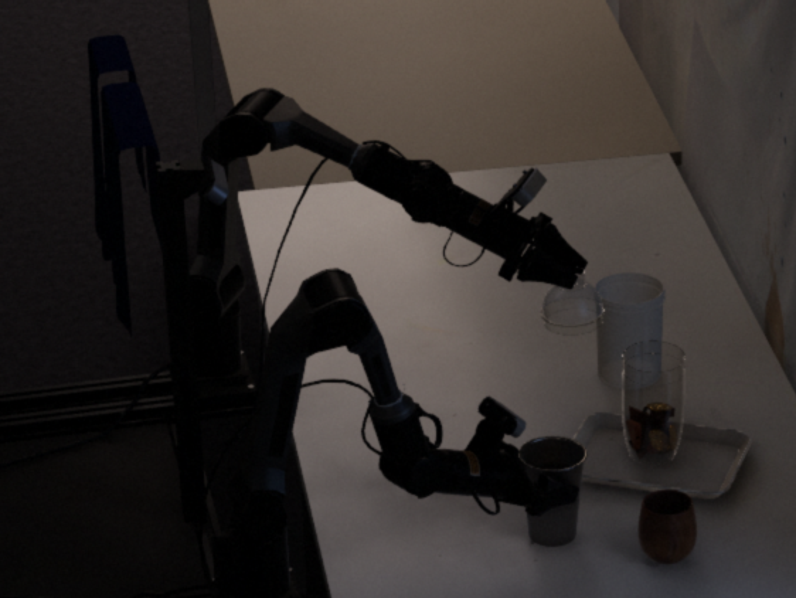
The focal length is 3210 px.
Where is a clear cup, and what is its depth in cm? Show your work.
Position in the image: (655, 376)
Endpoints: (653, 340), (653, 464)
Size in the image = 464 - 340 = 124 px
Real size ≈ 16.9 cm
Depth = focal length * real size / size in the image = 3210 * 16.9 / 124 = 437.5 cm
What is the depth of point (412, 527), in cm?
423.8
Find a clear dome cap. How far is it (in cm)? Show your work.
Position in the image: (577, 306)
Endpoints: (543, 301), (601, 301)
Size in the image = 601 - 543 = 58 px
Real size ≈ 7.8 cm
Depth = focal length * real size / size in the image = 3210 * 7.8 / 58 = 431.7 cm
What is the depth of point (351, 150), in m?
4.323
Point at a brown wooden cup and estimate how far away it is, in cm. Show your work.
Position in the image: (676, 534)
Endpoints: (667, 489), (667, 563)
Size in the image = 563 - 489 = 74 px
Real size ≈ 9.8 cm
Depth = focal length * real size / size in the image = 3210 * 9.8 / 74 = 425.1 cm
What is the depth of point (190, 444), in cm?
424.6
